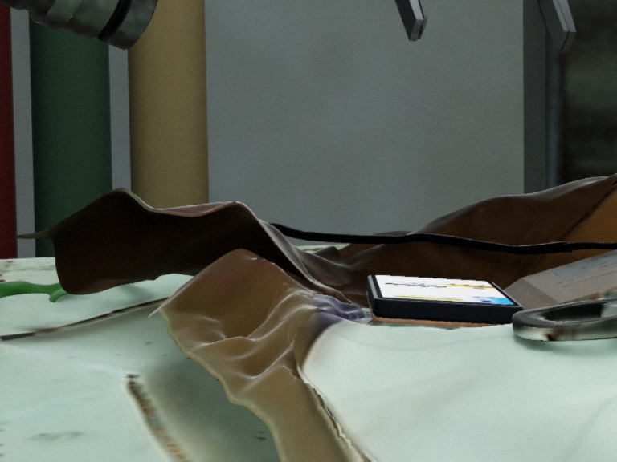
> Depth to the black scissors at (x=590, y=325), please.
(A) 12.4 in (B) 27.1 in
B
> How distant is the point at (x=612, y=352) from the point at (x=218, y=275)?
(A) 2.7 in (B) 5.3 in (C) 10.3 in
C
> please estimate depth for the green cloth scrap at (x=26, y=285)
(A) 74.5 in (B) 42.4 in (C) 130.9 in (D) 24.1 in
B
